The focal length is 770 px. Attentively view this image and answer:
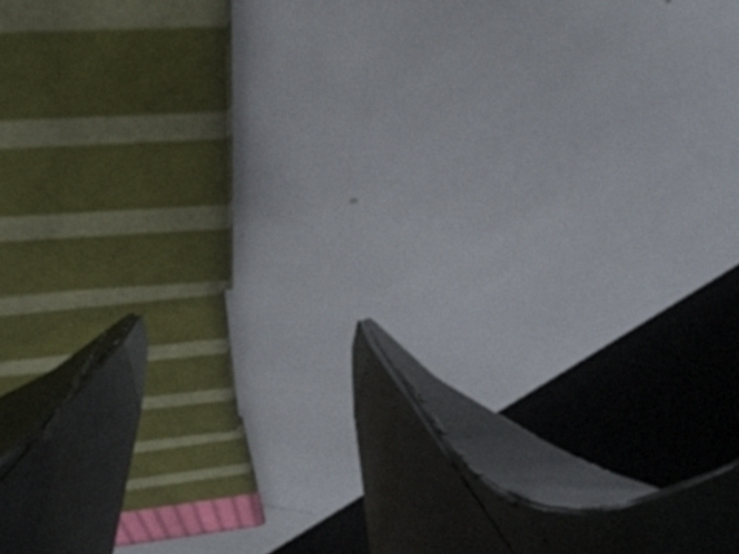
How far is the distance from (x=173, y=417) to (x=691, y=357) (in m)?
1.002

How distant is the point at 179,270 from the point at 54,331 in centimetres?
3.8

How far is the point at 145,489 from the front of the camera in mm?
264

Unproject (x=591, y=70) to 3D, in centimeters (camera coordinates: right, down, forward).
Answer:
(4.5, -4.2, 16.0)

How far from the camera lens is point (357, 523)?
4.801 ft

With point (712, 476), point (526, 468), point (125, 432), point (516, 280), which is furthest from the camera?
point (516, 280)

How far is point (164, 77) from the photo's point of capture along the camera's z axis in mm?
134

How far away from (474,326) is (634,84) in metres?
0.087

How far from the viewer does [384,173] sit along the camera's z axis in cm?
17.2

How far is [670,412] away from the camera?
1.103 meters

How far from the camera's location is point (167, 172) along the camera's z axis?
0.152 m

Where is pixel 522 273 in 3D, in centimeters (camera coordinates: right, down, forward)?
(4.0, -0.1, 21.2)

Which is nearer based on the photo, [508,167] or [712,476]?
[712,476]

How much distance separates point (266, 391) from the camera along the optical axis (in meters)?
0.236

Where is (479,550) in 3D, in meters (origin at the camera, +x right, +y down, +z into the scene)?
(0.010, 0.025, 0.076)

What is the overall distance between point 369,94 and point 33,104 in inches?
2.54

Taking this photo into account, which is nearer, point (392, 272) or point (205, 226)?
point (205, 226)

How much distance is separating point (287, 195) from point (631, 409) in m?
1.067

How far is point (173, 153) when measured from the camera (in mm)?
149

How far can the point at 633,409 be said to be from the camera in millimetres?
1144

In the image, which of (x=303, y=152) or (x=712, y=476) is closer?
(x=712, y=476)

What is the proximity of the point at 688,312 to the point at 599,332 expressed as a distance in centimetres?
95.3

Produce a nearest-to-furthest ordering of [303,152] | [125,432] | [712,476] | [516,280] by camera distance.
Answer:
1. [712,476]
2. [125,432]
3. [303,152]
4. [516,280]
